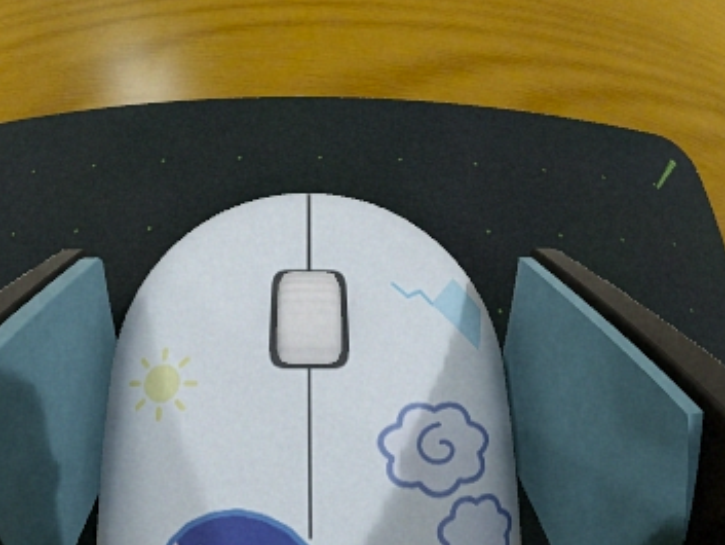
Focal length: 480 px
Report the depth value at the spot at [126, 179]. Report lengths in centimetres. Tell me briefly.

The estimated depth of the spot at [126, 179] from the camera is 10.8 cm.

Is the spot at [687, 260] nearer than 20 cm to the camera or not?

Yes.

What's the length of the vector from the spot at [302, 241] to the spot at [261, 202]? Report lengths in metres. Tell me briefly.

The spot at [261, 202] lies at a distance from the spot at [302, 241] of about 0.012 m.

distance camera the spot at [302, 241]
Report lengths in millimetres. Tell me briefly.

The camera sees the spot at [302, 241] at a depth of 71 mm.

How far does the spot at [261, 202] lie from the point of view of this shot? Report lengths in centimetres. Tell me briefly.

The spot at [261, 202] sits 7.7 cm from the camera.

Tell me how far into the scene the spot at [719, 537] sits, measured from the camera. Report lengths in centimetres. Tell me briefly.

From where the picture was taken, the spot at [719, 537] is about 2.7 cm away.

